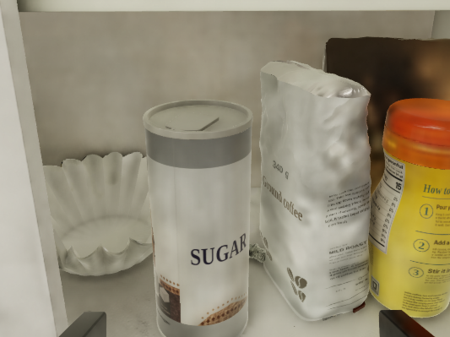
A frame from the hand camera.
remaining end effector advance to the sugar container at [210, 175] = 12.6 centimetres.
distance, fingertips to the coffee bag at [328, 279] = 22.3 centimetres.
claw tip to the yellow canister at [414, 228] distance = 22.5 centimetres.
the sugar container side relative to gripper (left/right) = Left.
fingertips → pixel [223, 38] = 40.0 centimetres.
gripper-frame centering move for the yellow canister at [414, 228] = Right 13.7 centimetres, up 1.2 centimetres.
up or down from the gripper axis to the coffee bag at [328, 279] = Down.
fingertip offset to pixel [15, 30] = Left 10.1 centimetres, up 11.8 centimetres, forward 3.3 centimetres.
